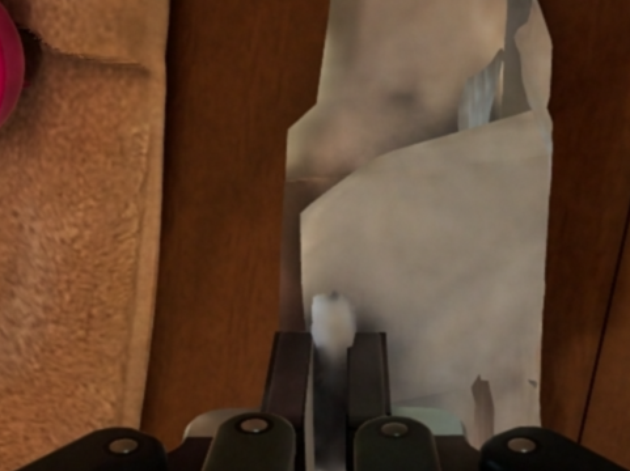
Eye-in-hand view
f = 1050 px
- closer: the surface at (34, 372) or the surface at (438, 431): The surface at (438, 431).
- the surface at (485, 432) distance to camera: 21.1 cm.
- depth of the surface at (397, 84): 20.2 cm.
